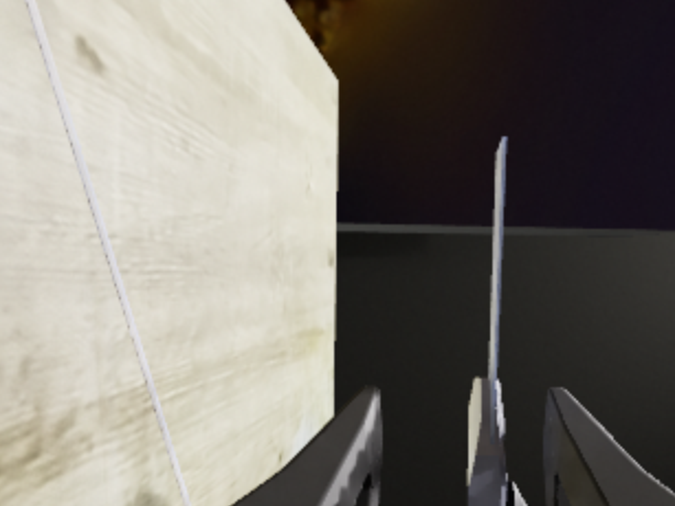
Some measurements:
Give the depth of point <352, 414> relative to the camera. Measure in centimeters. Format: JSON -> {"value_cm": 10.3}
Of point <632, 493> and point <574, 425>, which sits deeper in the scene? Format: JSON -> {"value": "point <574, 425>"}
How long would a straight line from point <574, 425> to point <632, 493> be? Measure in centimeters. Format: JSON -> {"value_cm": 2.1}
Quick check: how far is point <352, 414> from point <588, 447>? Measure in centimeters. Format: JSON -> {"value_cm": 3.5}
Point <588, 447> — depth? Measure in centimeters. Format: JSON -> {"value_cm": 8.6}
